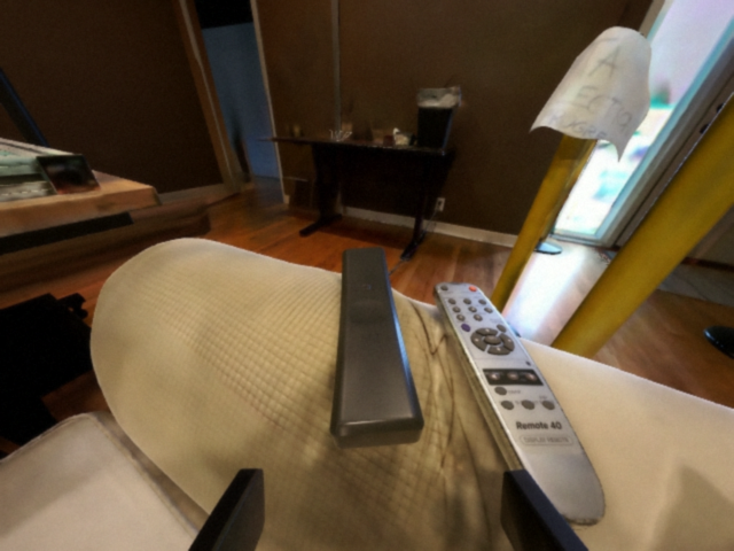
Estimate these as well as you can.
**Camera distance of the point at <699, 440> in metres? Tell me briefly.**
0.137m or so.

**Looking at this photo, what's the depth of the yellow belt post @ <697, 201> in metres? Tell me briefly.**
Looks like 0.284m.

**is the silver remote @ <475, 325> more distant from the lens than the dark remote @ <364, 269>**
no

**How far from the camera would you say the point at <705, 176> is in metres? Answer in a sentence.**
That's 0.275m.

**Which has the larger depth value, the point at <145, 318> or the point at <7, 421>? Answer in a sentence.**
The more distant is the point at <7, 421>.

**What's the z-distance of the point at <631, 305> from the camera in metres? Answer in a sentence.**
The camera is 0.366m from the point at <631, 305>.

